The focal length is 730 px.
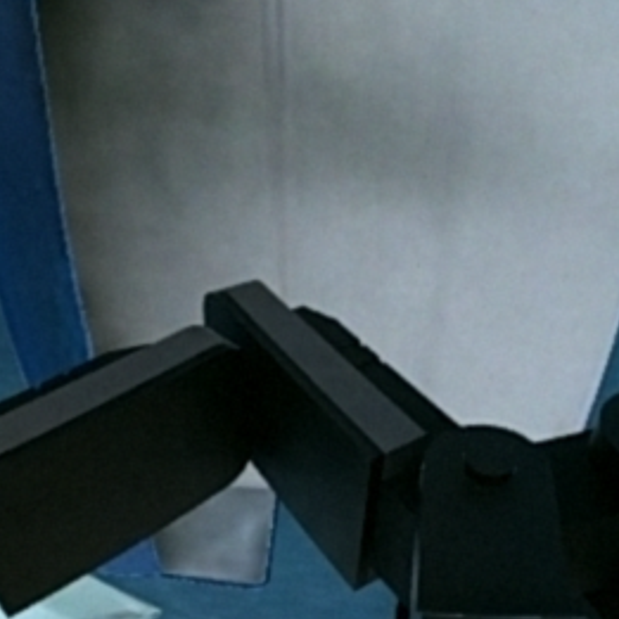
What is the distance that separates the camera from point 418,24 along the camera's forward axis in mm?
126

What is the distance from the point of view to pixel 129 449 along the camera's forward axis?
0.248ft

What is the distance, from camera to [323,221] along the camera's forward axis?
0.155m

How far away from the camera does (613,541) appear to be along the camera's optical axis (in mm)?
68

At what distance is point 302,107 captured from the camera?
0.454 ft

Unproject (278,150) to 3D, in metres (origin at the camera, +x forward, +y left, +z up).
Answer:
(0.145, 0.006, 0.032)

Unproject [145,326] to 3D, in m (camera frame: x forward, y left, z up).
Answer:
(0.177, 0.040, -0.005)

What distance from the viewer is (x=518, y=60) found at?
5.13 inches

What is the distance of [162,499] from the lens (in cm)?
8.3

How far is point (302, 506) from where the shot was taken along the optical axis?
8.5 cm

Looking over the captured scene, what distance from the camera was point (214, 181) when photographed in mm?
150

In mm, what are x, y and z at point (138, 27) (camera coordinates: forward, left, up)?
(128, 33, 53)

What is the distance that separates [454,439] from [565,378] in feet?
0.426
